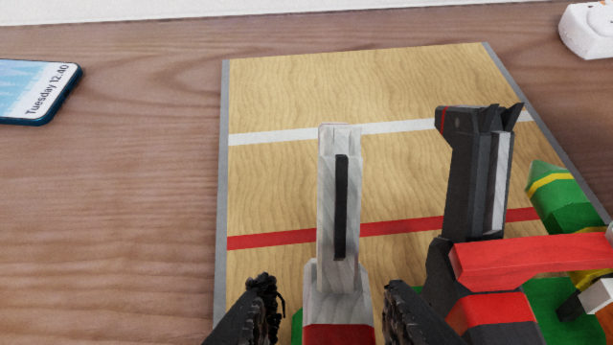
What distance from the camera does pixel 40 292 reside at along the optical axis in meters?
0.24

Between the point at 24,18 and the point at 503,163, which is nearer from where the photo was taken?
the point at 503,163

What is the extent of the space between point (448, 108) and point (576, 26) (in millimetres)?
319

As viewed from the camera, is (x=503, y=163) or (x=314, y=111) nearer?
(x=503, y=163)

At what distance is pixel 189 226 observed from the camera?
26.8cm

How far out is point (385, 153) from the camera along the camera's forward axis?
0.30 m

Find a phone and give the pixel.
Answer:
[25,96]

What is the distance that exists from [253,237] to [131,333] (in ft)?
0.28

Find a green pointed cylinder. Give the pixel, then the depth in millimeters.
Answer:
[556,184], 160 millimeters

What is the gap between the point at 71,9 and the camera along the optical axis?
0.42m

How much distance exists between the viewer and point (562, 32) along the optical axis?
15.86 inches

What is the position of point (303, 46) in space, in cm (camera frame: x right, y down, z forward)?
(-0.3, -12.4, 40.1)

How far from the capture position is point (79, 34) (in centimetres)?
41.6

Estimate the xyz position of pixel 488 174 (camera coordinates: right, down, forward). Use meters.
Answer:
(0.061, 0.001, 0.137)

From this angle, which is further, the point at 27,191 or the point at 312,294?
the point at 27,191

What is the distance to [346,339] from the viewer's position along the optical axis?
0.13 m

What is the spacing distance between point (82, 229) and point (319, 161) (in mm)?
208

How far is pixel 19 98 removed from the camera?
339 millimetres

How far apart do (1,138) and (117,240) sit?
150 mm
